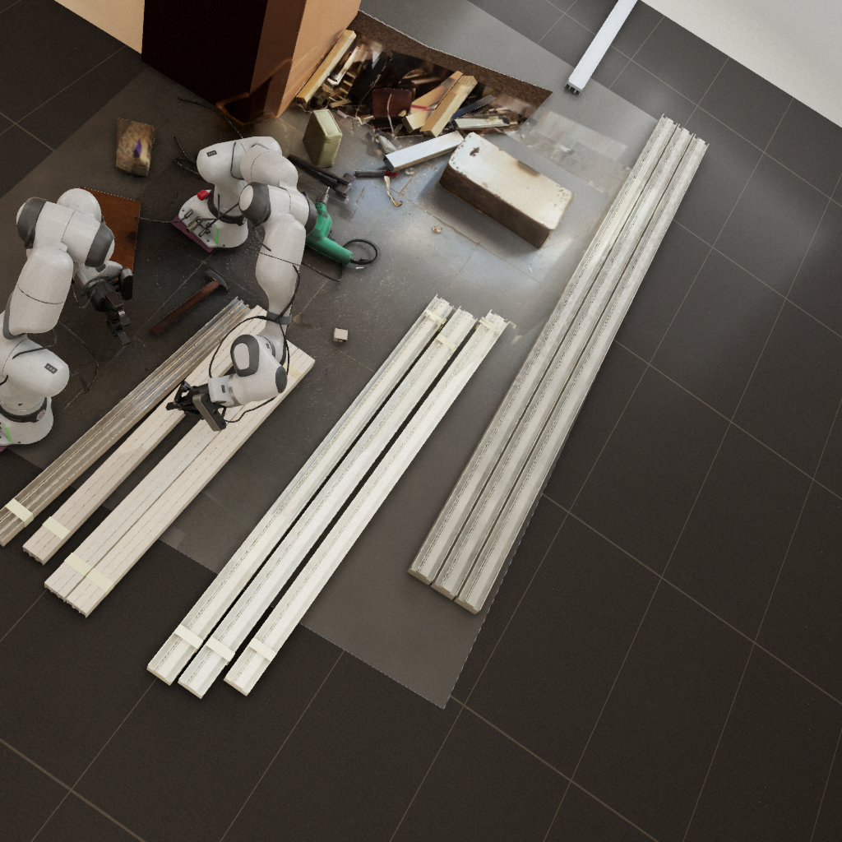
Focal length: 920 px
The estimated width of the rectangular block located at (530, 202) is 0.25m.
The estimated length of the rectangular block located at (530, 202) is 0.46m.
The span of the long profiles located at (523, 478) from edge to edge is 0.24m.
